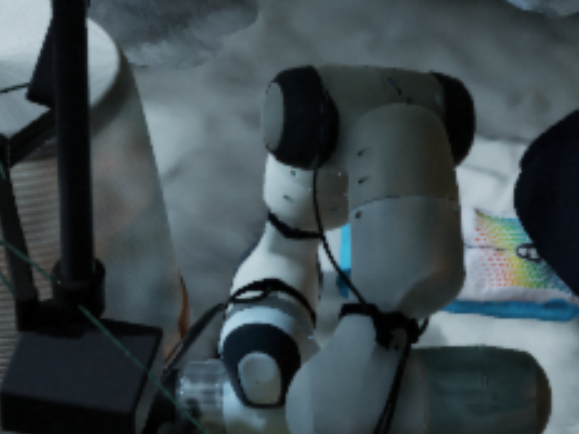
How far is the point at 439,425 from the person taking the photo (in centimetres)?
363.4

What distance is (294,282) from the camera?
13.650 ft

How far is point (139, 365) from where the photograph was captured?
12.227ft

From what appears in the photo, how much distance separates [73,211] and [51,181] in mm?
461

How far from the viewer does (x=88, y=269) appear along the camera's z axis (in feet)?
12.25

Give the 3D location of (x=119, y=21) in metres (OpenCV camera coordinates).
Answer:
(-0.214, -0.245, 4.810)

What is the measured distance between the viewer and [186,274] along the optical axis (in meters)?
4.53

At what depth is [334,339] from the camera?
12.046 feet

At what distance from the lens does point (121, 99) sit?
419.6 centimetres

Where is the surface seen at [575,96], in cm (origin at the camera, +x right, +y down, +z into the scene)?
(35.8, -15.1, 478.4)

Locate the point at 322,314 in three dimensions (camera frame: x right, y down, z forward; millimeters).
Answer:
(38, 115, 4489)

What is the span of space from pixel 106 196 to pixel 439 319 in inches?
19.59

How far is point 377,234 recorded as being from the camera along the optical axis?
3.69 metres

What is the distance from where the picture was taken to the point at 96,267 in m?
3.75

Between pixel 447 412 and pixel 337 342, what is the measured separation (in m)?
0.13
